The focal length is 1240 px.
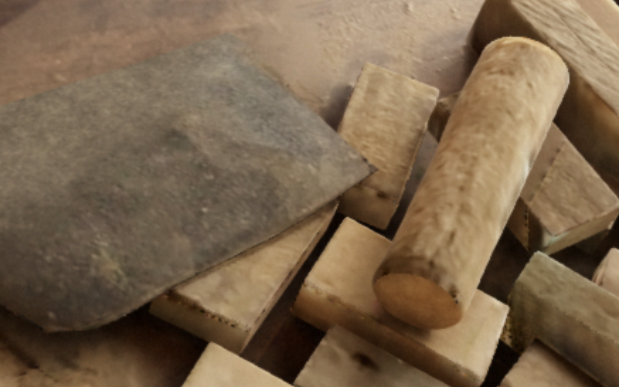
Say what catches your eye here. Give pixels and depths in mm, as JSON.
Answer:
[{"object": "long wooden cylinder", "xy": [470, 209], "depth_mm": 264}]

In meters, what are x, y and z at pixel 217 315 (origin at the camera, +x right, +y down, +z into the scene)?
(-0.019, 0.025, 0.260)

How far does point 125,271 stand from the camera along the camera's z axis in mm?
261

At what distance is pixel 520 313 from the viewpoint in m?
0.281

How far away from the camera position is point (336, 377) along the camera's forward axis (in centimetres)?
25.7

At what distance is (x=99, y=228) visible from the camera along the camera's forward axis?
26.8 centimetres

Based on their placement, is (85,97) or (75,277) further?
(85,97)

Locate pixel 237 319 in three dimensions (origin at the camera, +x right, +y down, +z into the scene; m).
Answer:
(-0.015, 0.026, 0.260)

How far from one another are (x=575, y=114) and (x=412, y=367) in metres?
0.102

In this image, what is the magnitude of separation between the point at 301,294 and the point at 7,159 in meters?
0.072

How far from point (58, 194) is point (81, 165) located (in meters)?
0.011

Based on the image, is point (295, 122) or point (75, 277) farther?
point (295, 122)

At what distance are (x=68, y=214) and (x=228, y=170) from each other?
0.126 feet

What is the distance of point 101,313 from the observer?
25.3 centimetres

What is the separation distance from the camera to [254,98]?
0.305 metres

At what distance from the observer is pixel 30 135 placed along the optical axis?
286 millimetres

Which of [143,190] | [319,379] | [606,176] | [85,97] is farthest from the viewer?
[606,176]

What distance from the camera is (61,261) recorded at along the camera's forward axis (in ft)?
0.852
